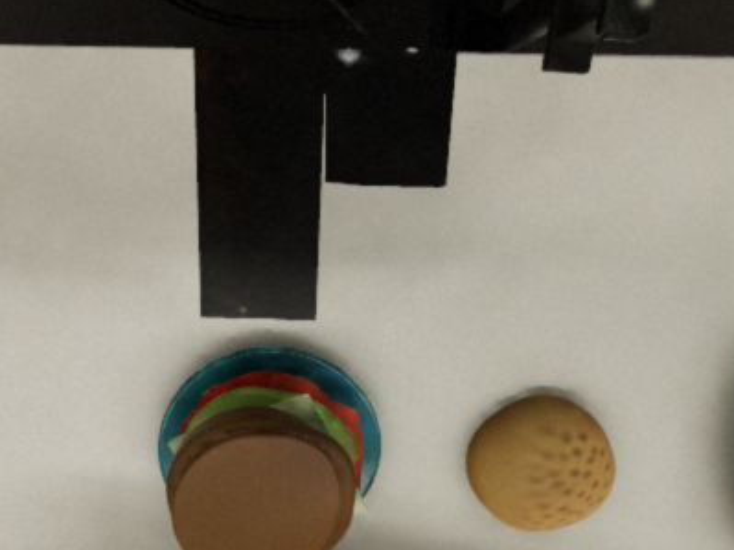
Query: Say the depth of the brown disc at x=243, y=499. No need to be exact.
Result: Roughly 16 centimeters from the viewpoint.
Query: From the point at x=313, y=280, how far is the toy burger bun at x=565, y=455? No need to be exact.
Result: That's roughly 13 centimeters.
Query: How much distance lies between the burger tomato at x=354, y=425 and the brown disc at x=243, y=499, point to point? No need to be exact.
Result: ~5 centimeters
